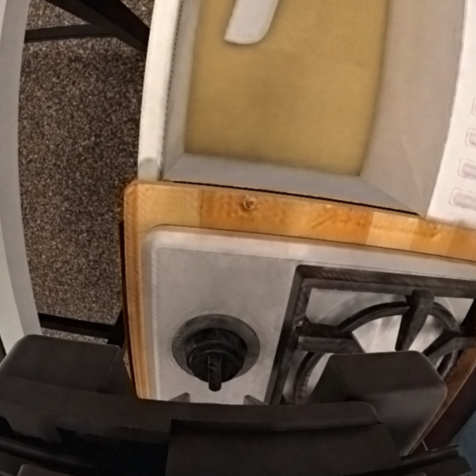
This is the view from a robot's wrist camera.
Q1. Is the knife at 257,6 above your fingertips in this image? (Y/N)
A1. Y

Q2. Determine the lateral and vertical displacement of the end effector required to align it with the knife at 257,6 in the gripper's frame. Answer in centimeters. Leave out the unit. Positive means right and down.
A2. 2.9, -21.0

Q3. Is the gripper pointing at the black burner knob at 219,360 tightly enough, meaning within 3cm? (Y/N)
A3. Y

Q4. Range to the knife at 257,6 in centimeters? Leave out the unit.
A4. 19.0

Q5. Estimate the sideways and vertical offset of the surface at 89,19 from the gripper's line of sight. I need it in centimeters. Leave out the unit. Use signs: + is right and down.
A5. -15.6, -26.0

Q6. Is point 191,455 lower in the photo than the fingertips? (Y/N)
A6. Y

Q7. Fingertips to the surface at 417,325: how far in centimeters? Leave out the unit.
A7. 11.1

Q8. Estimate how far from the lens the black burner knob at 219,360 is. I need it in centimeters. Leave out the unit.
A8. 15.6

